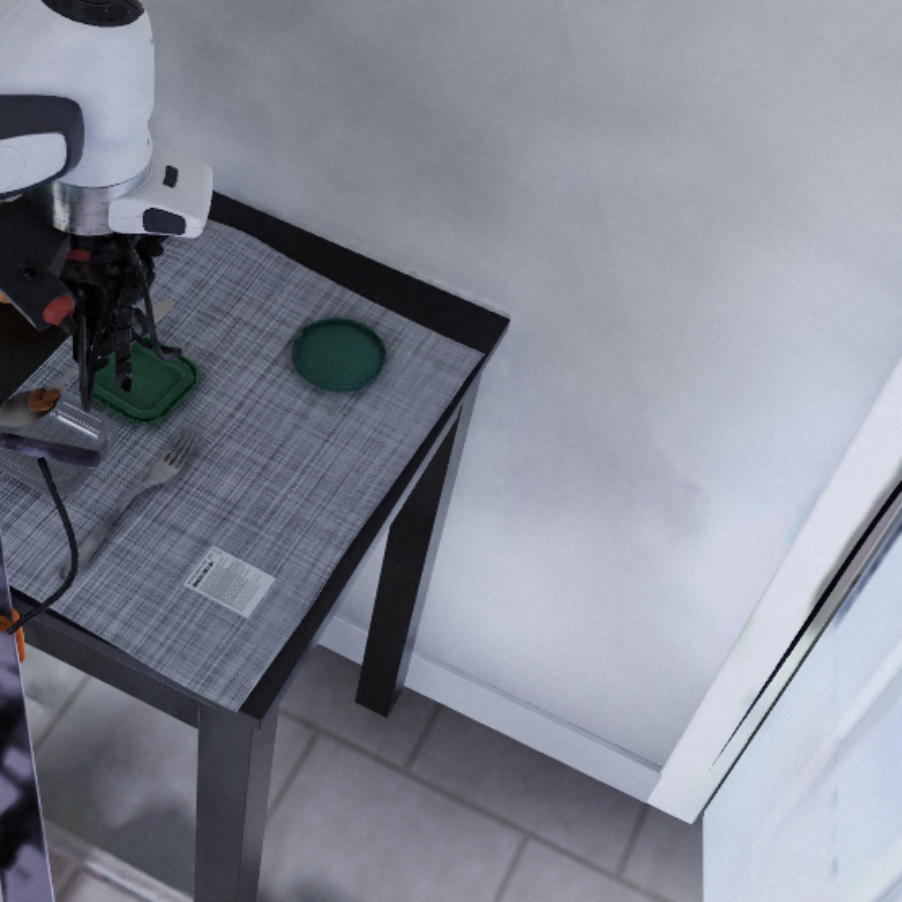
Q1. What's the grasp width for the green round dish near (320,346)?
A1. 0.09 m

Q2. Estimate the distance between the camera and the fork near (166,471).
A2. 1.27 m

